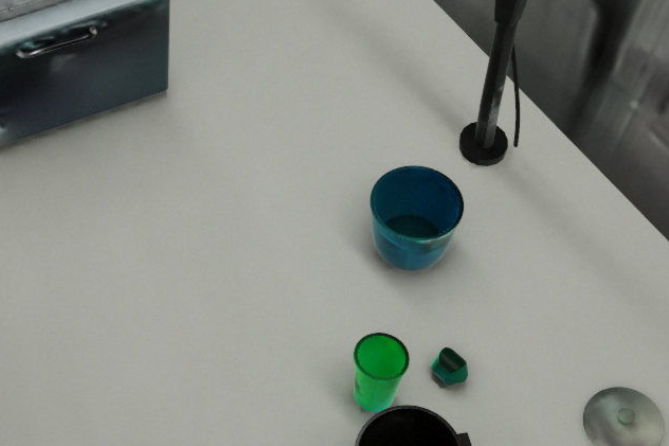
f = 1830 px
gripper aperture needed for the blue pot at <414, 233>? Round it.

about 0.1 m

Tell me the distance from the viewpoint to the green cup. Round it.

about 2.0 m

